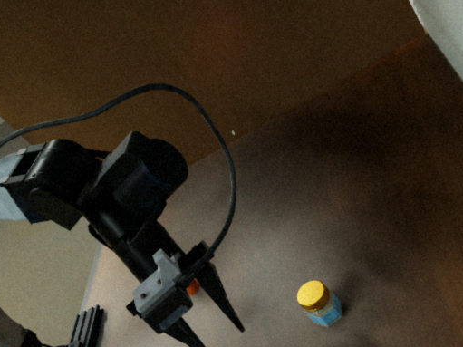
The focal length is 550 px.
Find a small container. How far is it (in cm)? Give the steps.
Position in the image: (331, 313)
Edges: (313, 321), (338, 300)
Size in pixels = √((338 - 313)² + (321 - 300)²) = 33 px
Real size ≈ 4.3 cm
Distance from the camera = focal length × real size / size in pixels = 550 × 4.3 / 33 = 71.7 cm
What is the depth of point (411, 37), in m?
1.033
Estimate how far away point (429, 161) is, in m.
0.794
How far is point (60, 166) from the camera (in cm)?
54.9
